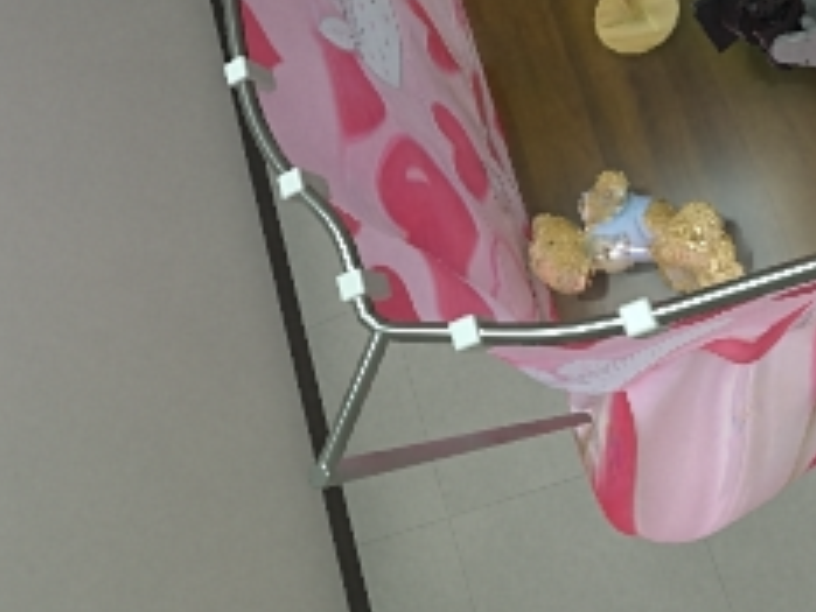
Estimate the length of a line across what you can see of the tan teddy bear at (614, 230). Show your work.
Real size: about 27.5 cm
Edges: (532, 230), (724, 230)
Apparent size = 724 - 532 = 192 px
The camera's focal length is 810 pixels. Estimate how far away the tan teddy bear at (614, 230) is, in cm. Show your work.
Distance from the camera = focal length * real size / apparent size = 810 * 27.5 / 192 = 116.0 cm
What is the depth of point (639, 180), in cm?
125.0
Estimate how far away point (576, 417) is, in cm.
116.7
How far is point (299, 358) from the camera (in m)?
2.259
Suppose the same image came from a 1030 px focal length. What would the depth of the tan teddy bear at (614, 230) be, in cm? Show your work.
Distance from the camera = focal length * real size / apparent size = 1030 * 27.5 / 192 = 147.5 cm
